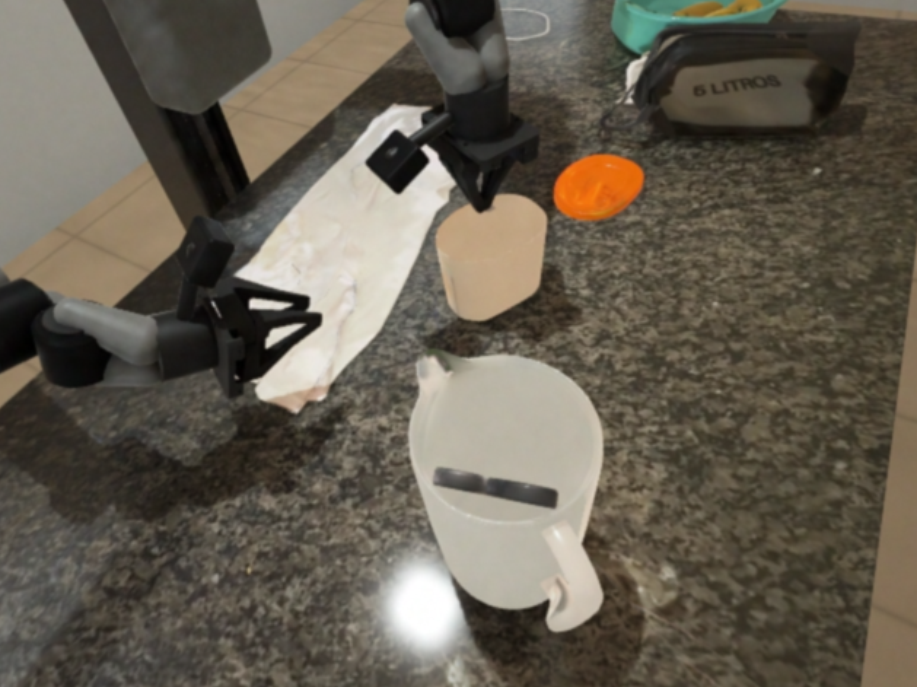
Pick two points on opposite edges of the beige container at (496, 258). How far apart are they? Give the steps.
Physical size ≈ 10.9 cm
Edges: (442, 268), (543, 246)
Size in pixels = √((543 - 442)² + (268 - 246)²) = 103 px
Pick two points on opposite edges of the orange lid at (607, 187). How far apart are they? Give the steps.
Physical size ≈ 10.7 cm
Edges: (555, 187), (641, 187)
Size in pixels = 641 - 555 = 86 px
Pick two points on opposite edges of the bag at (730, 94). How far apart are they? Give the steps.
Physical size ≈ 14.4 cm
Edges: (730, 23), (730, 137)
Size in pixels = 137 - 23 = 114 px
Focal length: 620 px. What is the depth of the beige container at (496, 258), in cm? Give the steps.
Distance from the camera = focal length · physical size / size in pixels = 620 · 10.9 / 103 = 65.6 cm
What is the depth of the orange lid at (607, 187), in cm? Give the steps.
Distance from the camera = focal length · physical size / size in pixels = 620 · 10.7 / 86 = 77.1 cm
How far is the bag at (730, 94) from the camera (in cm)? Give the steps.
Distance from the camera = focal length · physical size / size in pixels = 620 · 14.4 / 114 = 78.3 cm
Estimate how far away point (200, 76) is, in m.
0.76
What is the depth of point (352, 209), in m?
0.85
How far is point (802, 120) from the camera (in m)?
0.81
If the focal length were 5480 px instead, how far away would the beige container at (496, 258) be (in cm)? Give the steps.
Distance from the camera = focal length · physical size / size in pixels = 5480 · 10.9 / 103 = 579.9 cm
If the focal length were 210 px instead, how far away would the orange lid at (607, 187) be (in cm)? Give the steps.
Distance from the camera = focal length · physical size / size in pixels = 210 · 10.7 / 86 = 26.1 cm
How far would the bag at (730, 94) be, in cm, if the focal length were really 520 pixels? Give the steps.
Distance from the camera = focal length · physical size / size in pixels = 520 · 14.4 / 114 = 65.7 cm
